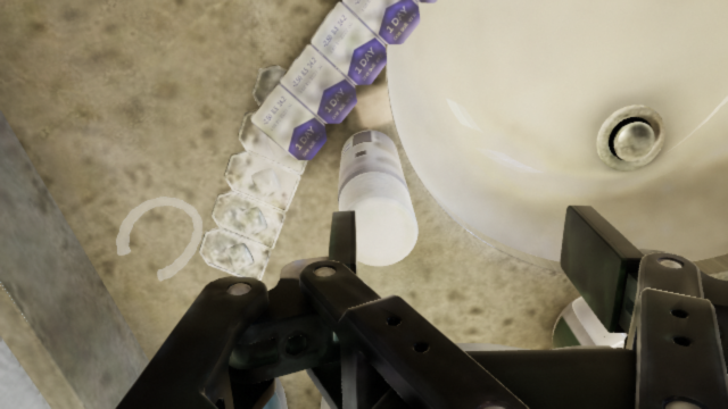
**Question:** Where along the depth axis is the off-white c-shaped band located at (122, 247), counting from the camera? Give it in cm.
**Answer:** 35.7 cm

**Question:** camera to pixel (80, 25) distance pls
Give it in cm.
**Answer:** 31.5 cm

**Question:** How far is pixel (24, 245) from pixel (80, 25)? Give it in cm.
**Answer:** 13.3 cm

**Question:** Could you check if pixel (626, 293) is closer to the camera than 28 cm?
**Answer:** yes

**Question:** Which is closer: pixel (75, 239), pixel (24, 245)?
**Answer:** pixel (24, 245)

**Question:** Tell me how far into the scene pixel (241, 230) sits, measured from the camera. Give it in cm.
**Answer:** 36.2 cm

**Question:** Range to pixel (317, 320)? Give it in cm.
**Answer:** 11.7 cm

